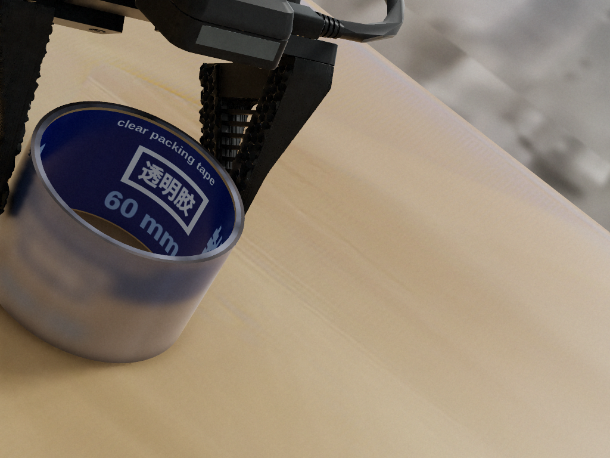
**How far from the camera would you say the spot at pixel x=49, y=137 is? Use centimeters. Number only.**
59.9

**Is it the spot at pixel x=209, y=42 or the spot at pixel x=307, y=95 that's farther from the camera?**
spot at pixel x=307, y=95

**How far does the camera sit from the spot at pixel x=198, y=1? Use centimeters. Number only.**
51.5

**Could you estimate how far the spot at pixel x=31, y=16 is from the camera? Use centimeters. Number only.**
55.0

